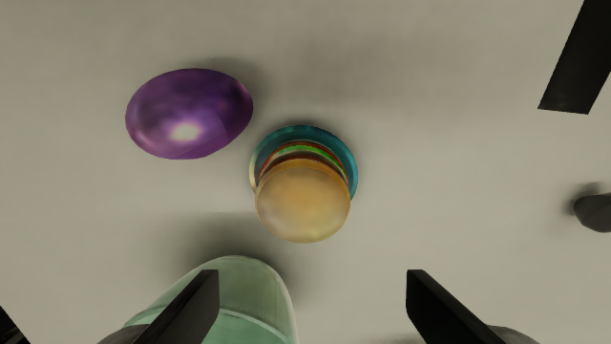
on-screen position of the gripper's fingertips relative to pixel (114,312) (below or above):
above
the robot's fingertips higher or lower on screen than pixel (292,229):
lower
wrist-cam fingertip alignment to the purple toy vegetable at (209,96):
left 6.1 cm, up 9.7 cm
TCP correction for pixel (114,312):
left 27.4 cm, down 15.2 cm
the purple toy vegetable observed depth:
11.0 cm
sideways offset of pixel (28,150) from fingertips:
left 27.2 cm
